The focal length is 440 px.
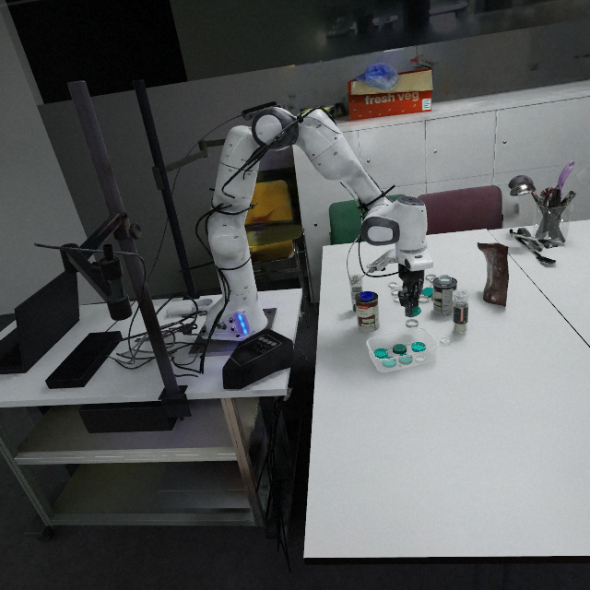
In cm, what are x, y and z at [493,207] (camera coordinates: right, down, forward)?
(111.0, -48.7, 245.6)

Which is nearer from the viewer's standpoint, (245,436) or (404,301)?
(404,301)

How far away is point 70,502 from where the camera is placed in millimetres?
1717

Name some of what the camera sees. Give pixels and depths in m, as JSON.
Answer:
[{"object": "brown pouch", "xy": [494, 280], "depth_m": 1.413}, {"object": "tin can", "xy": [366, 314], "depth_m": 1.383}, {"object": "clear plastic container", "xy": [384, 363], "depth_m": 1.208}]

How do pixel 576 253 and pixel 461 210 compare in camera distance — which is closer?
pixel 576 253

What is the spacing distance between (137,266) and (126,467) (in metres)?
1.16

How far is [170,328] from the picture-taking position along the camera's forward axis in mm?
1529

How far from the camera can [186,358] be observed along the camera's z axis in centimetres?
139.6

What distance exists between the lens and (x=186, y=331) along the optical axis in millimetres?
1444

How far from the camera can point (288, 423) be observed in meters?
1.99

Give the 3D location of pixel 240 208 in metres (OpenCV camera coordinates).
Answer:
(-0.164, -0.257, 1.311)

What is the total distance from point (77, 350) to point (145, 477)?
0.65 m

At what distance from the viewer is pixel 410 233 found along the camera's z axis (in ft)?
3.88

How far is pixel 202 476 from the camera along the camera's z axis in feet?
5.32

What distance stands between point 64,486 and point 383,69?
2619 mm

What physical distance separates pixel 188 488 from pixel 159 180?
1.11 metres

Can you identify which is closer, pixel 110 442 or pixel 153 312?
pixel 153 312

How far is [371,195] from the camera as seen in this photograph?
4.234 feet
